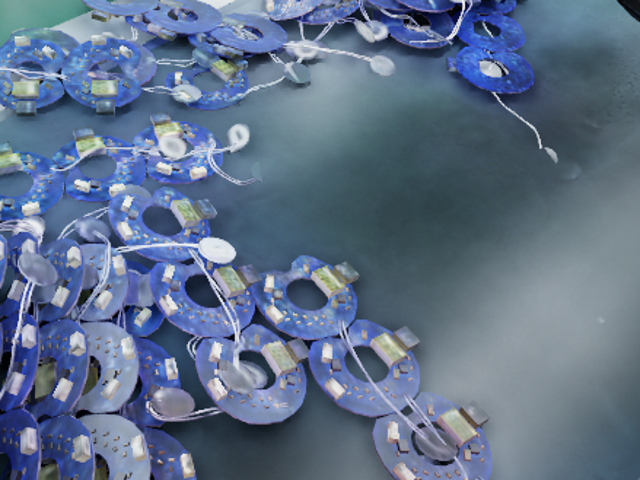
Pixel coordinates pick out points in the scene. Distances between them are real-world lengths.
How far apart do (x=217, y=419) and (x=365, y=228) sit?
131 millimetres

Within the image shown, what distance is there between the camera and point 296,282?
36.4cm

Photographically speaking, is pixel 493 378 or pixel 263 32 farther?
pixel 263 32

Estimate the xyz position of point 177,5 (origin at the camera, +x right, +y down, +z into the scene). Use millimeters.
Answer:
(-91, -150, 488)

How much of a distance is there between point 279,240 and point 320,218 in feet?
0.088

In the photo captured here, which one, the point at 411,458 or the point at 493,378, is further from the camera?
the point at 493,378

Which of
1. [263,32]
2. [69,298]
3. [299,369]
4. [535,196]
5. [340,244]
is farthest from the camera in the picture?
[263,32]

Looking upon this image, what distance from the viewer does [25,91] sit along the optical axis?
1.344 ft

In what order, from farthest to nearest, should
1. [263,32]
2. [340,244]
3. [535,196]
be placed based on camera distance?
[263,32]
[535,196]
[340,244]

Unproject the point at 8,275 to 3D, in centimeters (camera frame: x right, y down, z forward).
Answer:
(-14.2, 1.6, 33.9)

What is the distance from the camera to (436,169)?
43.2 centimetres

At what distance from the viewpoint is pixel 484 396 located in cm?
33.9

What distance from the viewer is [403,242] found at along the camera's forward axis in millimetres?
391

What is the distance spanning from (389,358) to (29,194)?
191 millimetres

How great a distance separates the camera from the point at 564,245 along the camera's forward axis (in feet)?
1.337

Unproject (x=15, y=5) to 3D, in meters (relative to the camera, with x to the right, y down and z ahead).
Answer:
(-0.198, -0.153, 0.487)

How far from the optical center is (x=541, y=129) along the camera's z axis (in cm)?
47.0

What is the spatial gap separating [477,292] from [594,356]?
0.058m

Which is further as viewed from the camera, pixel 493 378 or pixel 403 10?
pixel 403 10

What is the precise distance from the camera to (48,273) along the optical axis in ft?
0.973

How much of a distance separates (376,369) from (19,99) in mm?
243

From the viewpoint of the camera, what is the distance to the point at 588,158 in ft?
1.502

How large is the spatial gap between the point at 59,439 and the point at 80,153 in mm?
171
